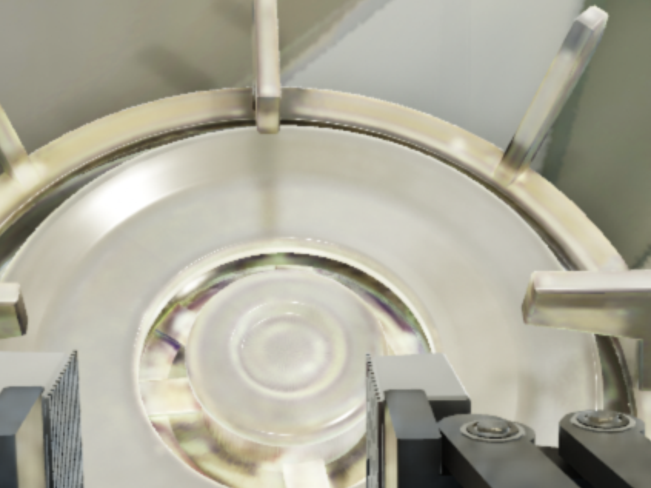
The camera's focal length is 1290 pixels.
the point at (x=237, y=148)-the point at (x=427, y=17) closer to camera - the point at (x=237, y=148)
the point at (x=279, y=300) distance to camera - 282 millimetres
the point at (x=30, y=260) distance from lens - 289 millimetres
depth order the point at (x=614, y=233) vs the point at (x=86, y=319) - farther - the point at (x=614, y=233)
